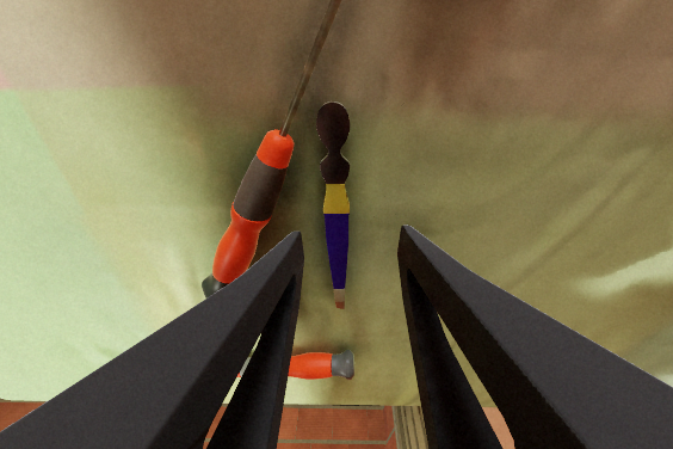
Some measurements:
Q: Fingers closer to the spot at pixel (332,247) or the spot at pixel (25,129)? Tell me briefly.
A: The spot at pixel (332,247) is the closer one.
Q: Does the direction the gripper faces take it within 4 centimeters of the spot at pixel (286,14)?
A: No
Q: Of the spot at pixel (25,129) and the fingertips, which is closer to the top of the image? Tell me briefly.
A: The spot at pixel (25,129) is nearer the top of the image than the fingertips.
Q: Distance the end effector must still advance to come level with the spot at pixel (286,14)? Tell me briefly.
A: I'd say 1.8 centimeters.
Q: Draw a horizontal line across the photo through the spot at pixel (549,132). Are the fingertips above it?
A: No.
